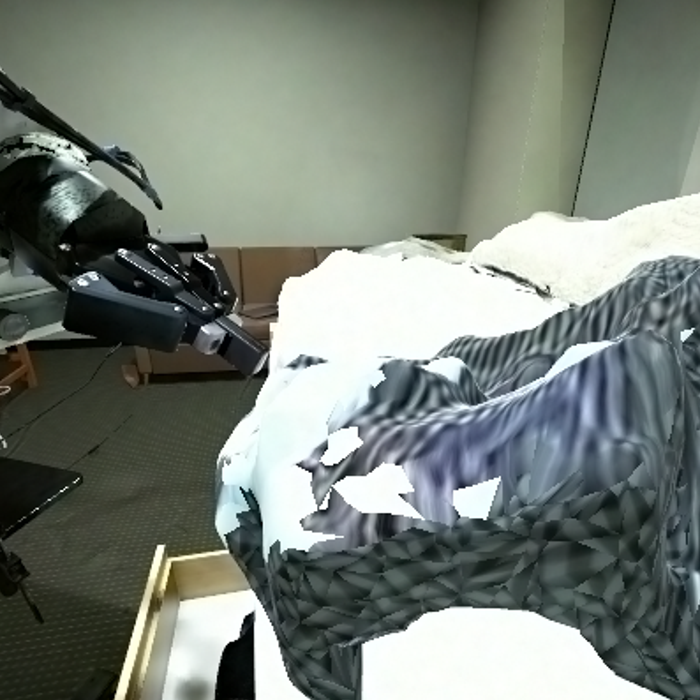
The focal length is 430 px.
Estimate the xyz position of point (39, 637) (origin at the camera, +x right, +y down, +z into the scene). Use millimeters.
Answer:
(-967, 906, 1328)

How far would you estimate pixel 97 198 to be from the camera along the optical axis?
0.271m

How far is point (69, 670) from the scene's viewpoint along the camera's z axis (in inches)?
48.42

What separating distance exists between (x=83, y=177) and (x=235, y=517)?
0.800 feet

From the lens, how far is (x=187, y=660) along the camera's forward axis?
95.8 centimetres

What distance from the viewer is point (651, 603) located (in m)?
0.107

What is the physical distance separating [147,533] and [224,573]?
2.735 feet

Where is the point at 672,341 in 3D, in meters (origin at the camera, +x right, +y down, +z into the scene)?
(0.119, -0.002, 0.156)

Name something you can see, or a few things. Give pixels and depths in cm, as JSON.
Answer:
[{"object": "dark checked cloth", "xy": [625, 510], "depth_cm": 9.2}]

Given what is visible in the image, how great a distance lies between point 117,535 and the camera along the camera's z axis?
1734 millimetres

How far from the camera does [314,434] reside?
0.141 metres

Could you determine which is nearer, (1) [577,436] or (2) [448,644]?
(1) [577,436]

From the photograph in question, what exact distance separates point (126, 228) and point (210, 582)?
1.080m

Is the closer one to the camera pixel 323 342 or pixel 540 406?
pixel 540 406

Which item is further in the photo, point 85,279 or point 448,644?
point 85,279

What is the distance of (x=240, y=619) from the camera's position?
1.051 meters

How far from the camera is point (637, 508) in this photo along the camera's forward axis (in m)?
0.092

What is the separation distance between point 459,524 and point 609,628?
2.28 inches
